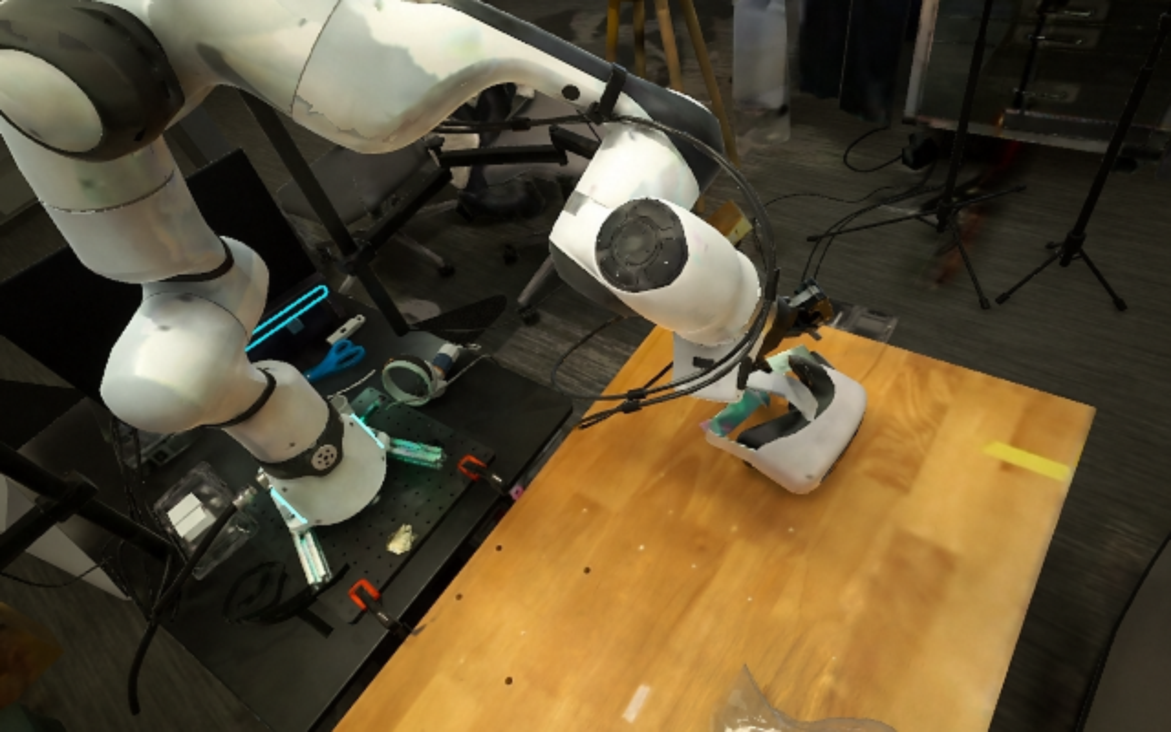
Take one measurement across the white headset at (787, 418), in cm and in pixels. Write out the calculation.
True size: about 18.6 cm
Endpoints: (750, 468), (830, 363)
Apparent size = sqrt((830 - 750)^2 + (468 - 363)^2) = 132 px
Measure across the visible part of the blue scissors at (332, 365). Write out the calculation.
True size: about 9.4 cm
Endpoints: (316, 380), (355, 346)
Apparent size = sqrt((355 - 316)^2 + (380 - 346)^2) = 52 px
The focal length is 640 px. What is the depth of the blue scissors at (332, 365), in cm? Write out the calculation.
Distance from the camera = focal length * true size / apparent size = 640 * 9.4 / 52 = 115.7 cm
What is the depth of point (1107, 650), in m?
1.233
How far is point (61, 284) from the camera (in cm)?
88.7
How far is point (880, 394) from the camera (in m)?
0.905
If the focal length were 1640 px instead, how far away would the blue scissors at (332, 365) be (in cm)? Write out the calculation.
Distance from the camera = focal length * true size / apparent size = 1640 * 9.4 / 52 = 296.5 cm
